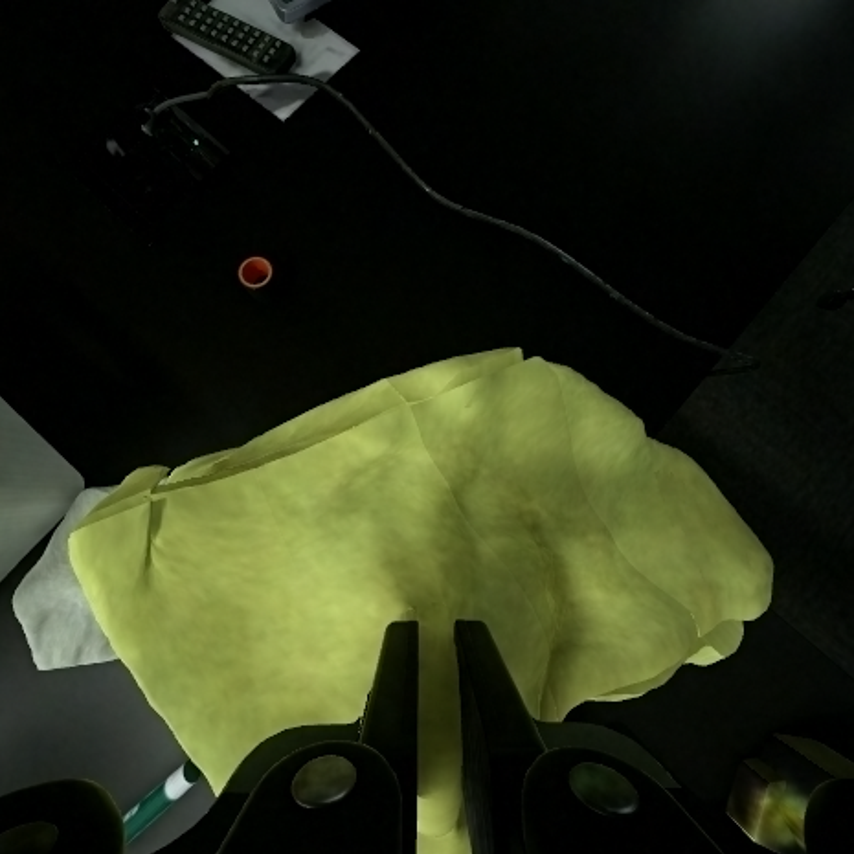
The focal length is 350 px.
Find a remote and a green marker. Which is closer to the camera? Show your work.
Remote: at (226, 43), depth ≈ 39.9 cm
Green marker: at (162, 794), depth ≈ 28.6 cm
Comparison: 28.6 < 39.9
Closer: green marker
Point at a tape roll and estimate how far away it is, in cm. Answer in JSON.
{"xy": [261, 292], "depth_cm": 35.4}
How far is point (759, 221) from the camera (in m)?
0.384
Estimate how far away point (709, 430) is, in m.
1.089
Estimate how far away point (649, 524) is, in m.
0.120
